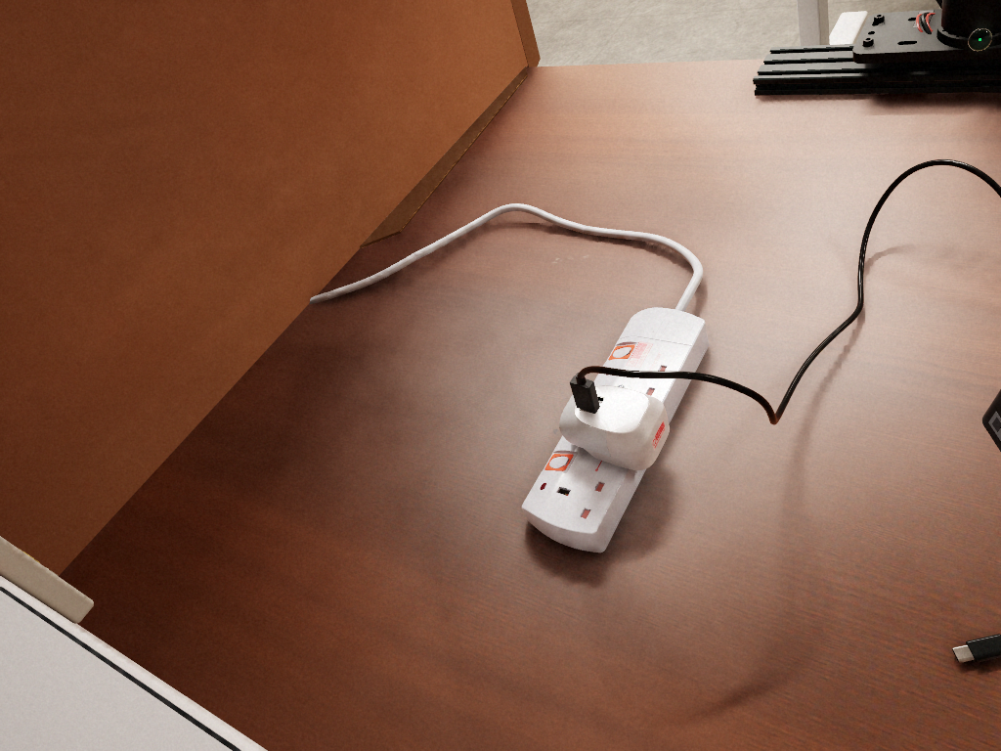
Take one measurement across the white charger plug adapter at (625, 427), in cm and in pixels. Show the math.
True span ≈ 7.1 cm
Edges: (565, 407), (665, 441)
Apparent span = √((665 - 565)² + (441 - 407)²) = 106 px
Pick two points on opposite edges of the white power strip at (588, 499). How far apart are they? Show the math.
True span ≈ 6.6 cm
Edges: (539, 474), (622, 516)
Apparent span = √((622 - 539)² + (516 - 474)²) = 93 px
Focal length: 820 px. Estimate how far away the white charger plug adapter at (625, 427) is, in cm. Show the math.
Distance from the camera = focal length · true span / apparent span = 820 · 7.1 / 106 = 54.9 cm
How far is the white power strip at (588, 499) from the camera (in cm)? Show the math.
Distance from the camera = focal length · true span / apparent span = 820 · 6.6 / 93 = 58.2 cm
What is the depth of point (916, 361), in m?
0.562
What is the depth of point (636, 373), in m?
0.460
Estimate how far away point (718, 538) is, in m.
0.523
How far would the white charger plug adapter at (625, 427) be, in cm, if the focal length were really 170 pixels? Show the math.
Distance from the camera = focal length · true span / apparent span = 170 · 7.1 / 106 = 11.4 cm
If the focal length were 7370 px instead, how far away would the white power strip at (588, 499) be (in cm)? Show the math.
Distance from the camera = focal length · true span / apparent span = 7370 · 6.6 / 93 = 523.0 cm
